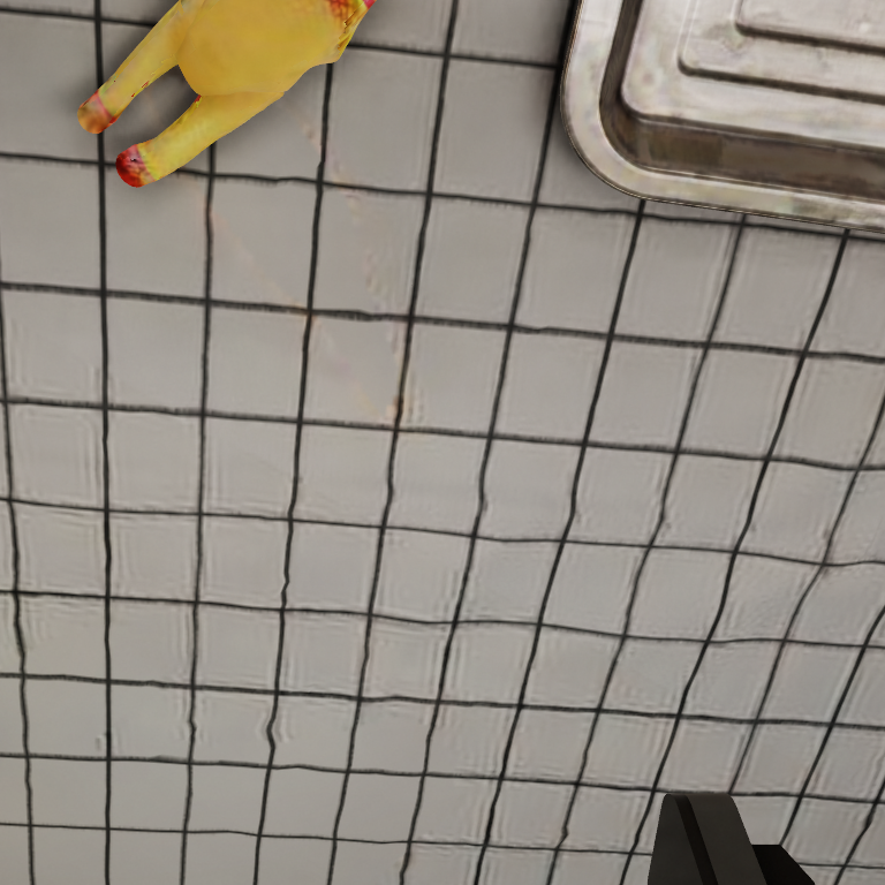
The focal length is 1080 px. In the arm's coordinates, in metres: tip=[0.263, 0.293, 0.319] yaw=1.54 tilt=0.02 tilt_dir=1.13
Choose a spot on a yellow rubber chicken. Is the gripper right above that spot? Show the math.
Yellow rubber chicken: pixel (281, 45)
Spot straight below the gripper: (324, 176)
Offset right in the picture ~ -0.013 m
Offset up in the picture ~ 0.049 m
Picture right, in the arm's axes = (cos(yaw), sin(yaw)) = (cos(1.54), sin(1.54)) = (0.031, 1.000)
Picture up, in the arm's axes = (-sin(yaw), cos(yaw)) = (-1.000, 0.031)
Move = offset right * picture right + offset up * picture up = -0.013 * (0.031, 1.000) + 0.049 * (-1.000, 0.031) = (-0.049, -0.011) m
New position = tip + move = (0.263, 0.293) + (-0.049, -0.011) = (0.214, 0.282) m
Length of the move = sqrt((-0.049)**2 + (-0.011)**2) = 0.050 m
Lined up (within 0.02 m)? 0.050 >= 0.02, so no
